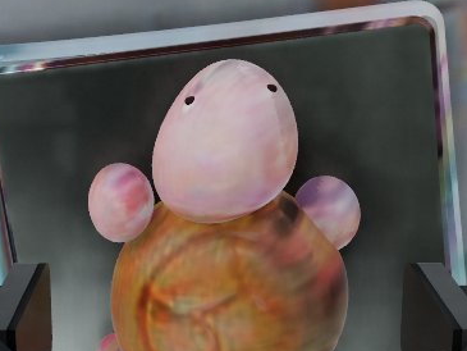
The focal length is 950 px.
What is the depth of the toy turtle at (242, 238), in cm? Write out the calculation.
Real size ~ 5.2 cm
Endpoints: (104, 238), (352, 238)
Size in the image = 352 - 104 = 248 px
Depth = focal length * real size / size in the image = 950 * 5.2 / 248 = 19.9 cm
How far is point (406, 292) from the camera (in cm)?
19.6
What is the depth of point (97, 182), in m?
0.197
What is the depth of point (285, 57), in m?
0.203
